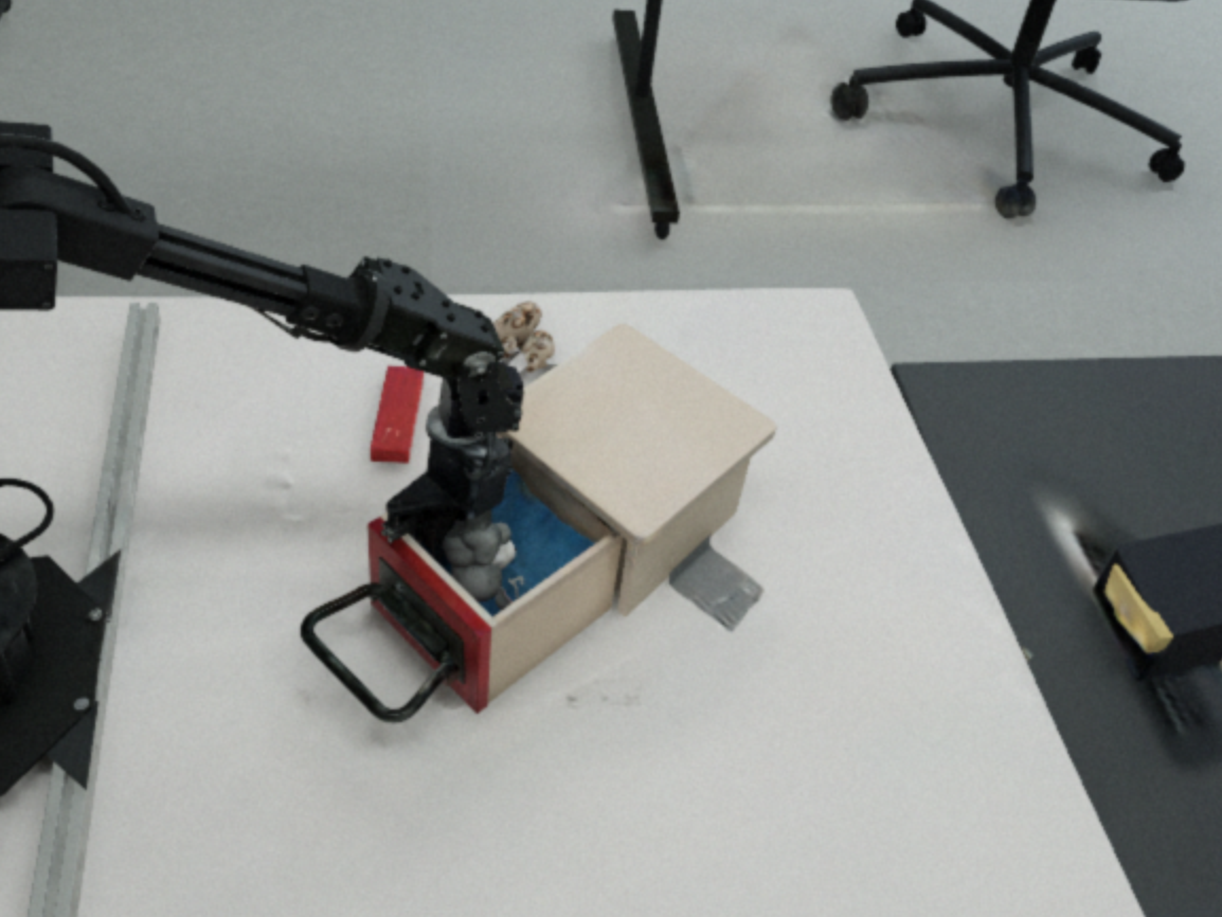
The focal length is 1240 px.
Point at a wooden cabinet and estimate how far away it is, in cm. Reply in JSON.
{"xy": [659, 458], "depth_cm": 86.3}
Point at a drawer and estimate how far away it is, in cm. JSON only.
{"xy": [426, 613], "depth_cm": 79.1}
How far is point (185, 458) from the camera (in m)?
0.926
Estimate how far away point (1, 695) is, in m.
0.733
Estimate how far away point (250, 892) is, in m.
0.706
